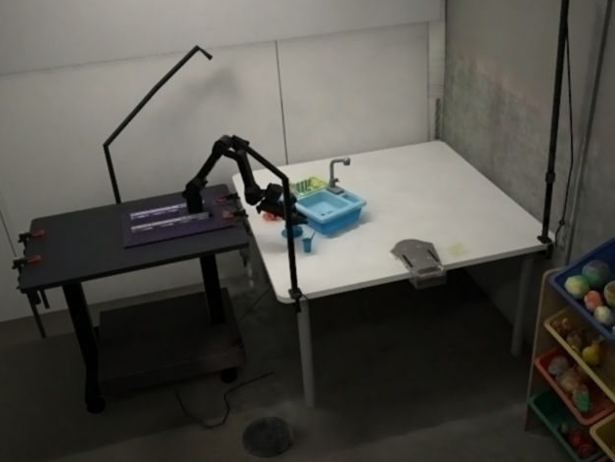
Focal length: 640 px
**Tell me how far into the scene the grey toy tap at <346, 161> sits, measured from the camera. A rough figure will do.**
2.8 metres

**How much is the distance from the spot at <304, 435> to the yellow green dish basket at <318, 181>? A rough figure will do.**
1.2 metres

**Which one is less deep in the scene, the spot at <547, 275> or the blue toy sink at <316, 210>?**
The spot at <547, 275>

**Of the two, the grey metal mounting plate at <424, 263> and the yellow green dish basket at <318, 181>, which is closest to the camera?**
The grey metal mounting plate

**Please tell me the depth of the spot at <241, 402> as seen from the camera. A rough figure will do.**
2.9 metres

